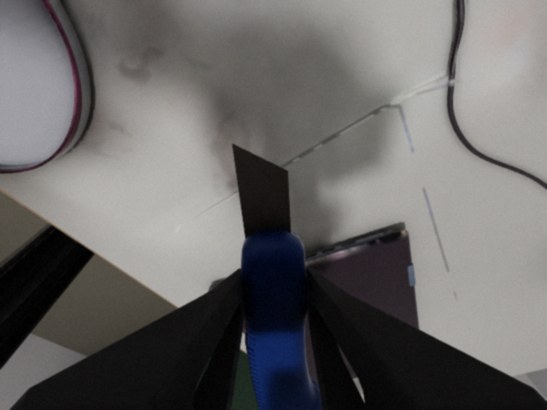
What side-to-side motion aligns the claw with the thin black cable at <461, 11>?
[A] right 12.1 cm
[B] left 12.1 cm
=> A
Based on the wrist camera, what up or down move of the end effector aligns it with the thin black cable at <461, 11>?
[A] up 13.7 cm
[B] down 13.7 cm
=> A
What's the remaining forward stroke to the thin black cable at <461, 11>?
[A] 13.7 cm
[B] 6.3 cm
[C] 9.3 cm
[D] 20.2 cm
=> C
